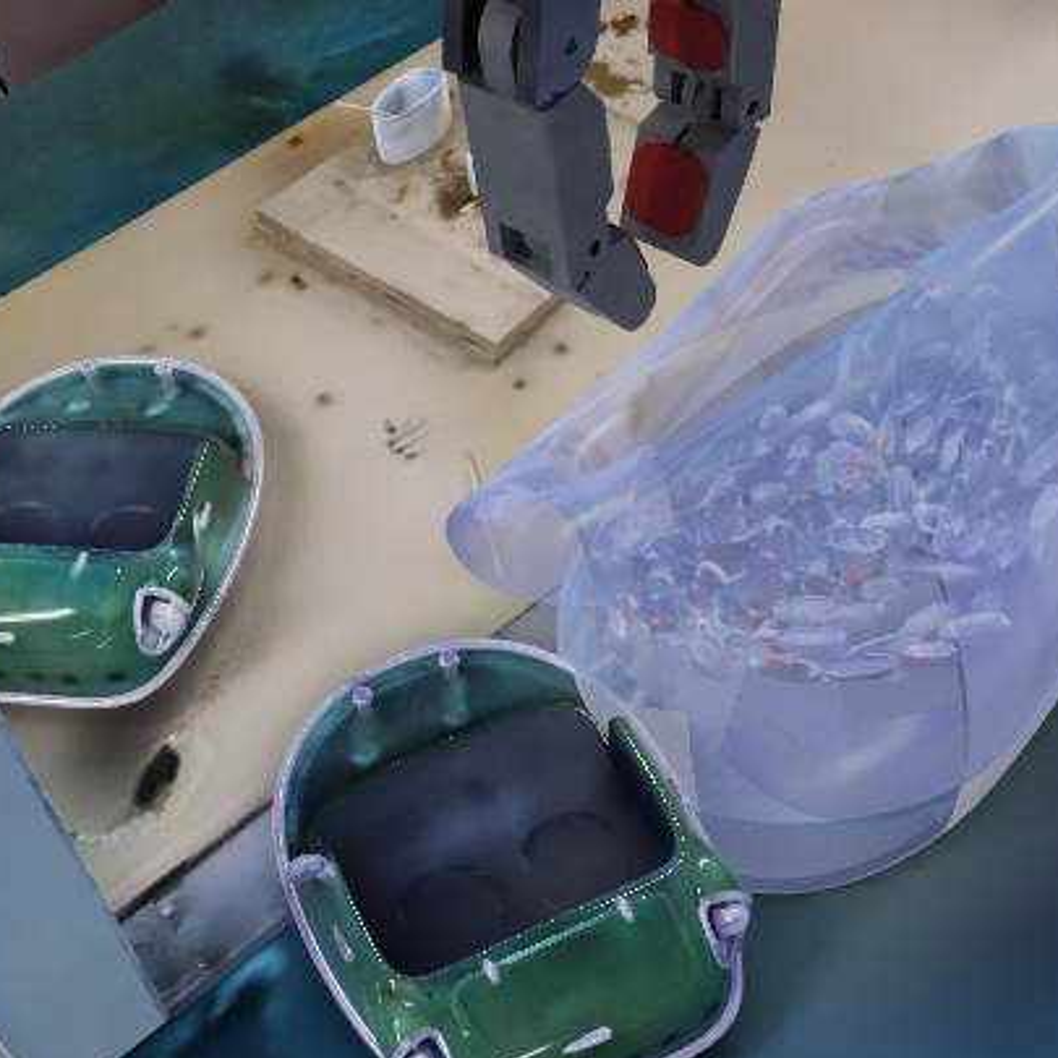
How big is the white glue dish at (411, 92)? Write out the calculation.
True span ~ 4.0 cm
Edges: (404, 73), (418, 153)
Span in pixels = sqrt((418 - 404)**2 + (153 - 73)**2) = 81 px
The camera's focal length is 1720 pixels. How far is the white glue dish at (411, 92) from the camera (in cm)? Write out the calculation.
Distance = focal length * true span / span in pixels = 1720 * 4.0 / 81 = 84.9 cm
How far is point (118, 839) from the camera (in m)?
0.64
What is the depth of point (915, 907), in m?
0.60
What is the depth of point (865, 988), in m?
0.58
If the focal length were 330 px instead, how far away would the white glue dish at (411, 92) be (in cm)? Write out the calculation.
Distance = focal length * true span / span in pixels = 330 * 4.0 / 81 = 16.3 cm
